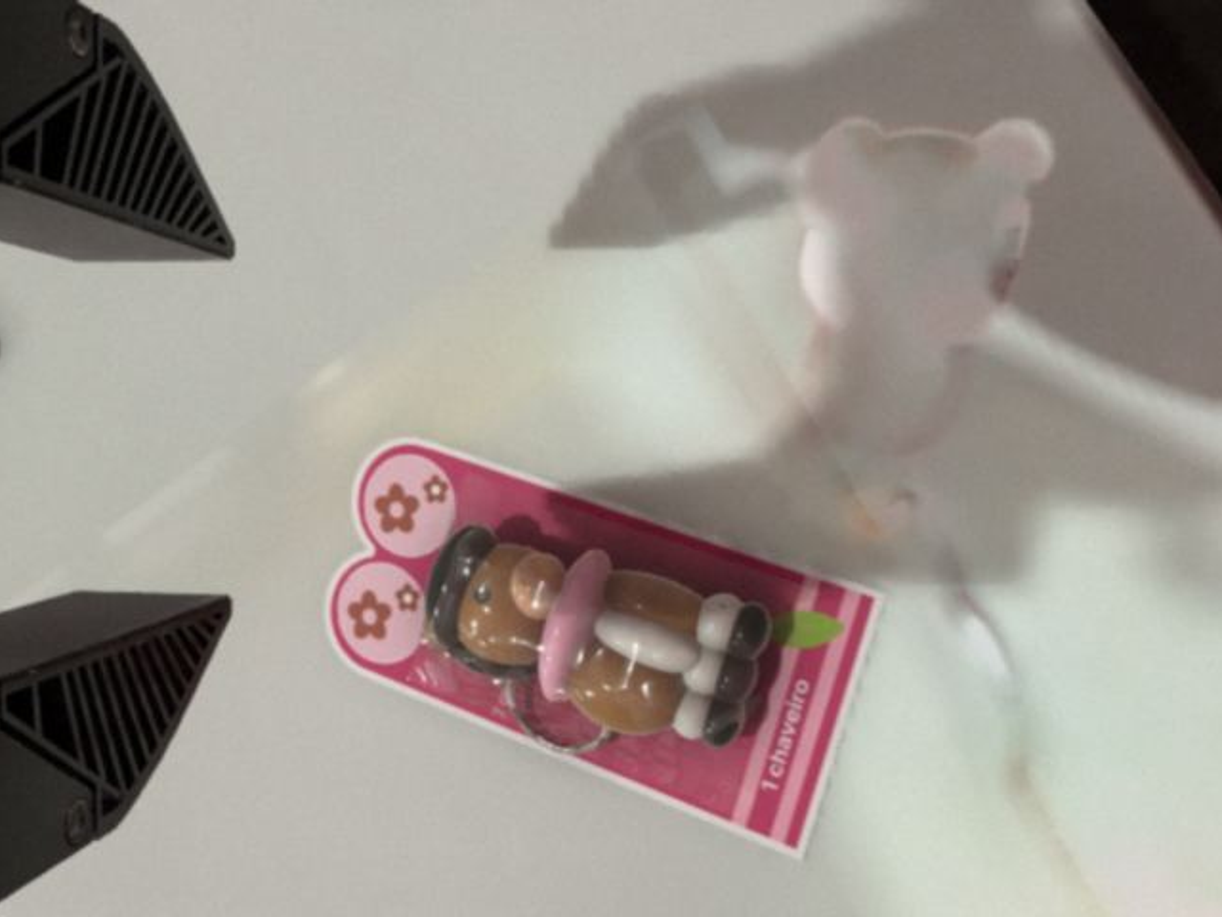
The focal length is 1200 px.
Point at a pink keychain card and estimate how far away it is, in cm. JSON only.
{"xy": [640, 610], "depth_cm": 25.1}
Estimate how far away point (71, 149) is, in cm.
14.3
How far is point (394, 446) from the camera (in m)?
0.296
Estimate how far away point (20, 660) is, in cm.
14.0
